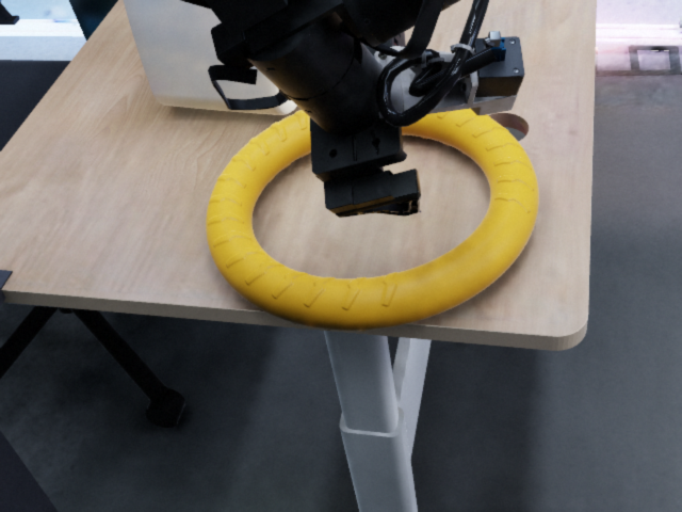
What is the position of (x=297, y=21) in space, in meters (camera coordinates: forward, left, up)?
(0.474, 0.024, 0.130)

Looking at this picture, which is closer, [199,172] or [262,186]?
[262,186]

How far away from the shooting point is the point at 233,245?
2.245 ft

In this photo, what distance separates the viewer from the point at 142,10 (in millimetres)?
797

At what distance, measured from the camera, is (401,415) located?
0.84 metres

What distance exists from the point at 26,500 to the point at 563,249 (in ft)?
1.85

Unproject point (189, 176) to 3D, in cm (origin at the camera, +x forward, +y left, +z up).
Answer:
(82.2, 14.6, 7.6)

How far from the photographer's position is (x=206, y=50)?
81.1 centimetres

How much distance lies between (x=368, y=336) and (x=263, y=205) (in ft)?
0.52

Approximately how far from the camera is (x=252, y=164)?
0.76m

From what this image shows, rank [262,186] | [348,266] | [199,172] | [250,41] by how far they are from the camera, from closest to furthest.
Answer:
1. [250,41]
2. [348,266]
3. [262,186]
4. [199,172]

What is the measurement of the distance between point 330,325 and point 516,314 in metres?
0.14

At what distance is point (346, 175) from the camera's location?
0.57 m

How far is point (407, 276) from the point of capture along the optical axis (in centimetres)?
63.2

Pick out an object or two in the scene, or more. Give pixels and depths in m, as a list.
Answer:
- yellow ring [237,260]: 0.673 m
- office chair [171,403]: 1.308 m

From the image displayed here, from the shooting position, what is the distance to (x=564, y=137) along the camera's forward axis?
2.597 ft

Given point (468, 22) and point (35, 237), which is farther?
point (35, 237)

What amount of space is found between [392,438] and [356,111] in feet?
1.28
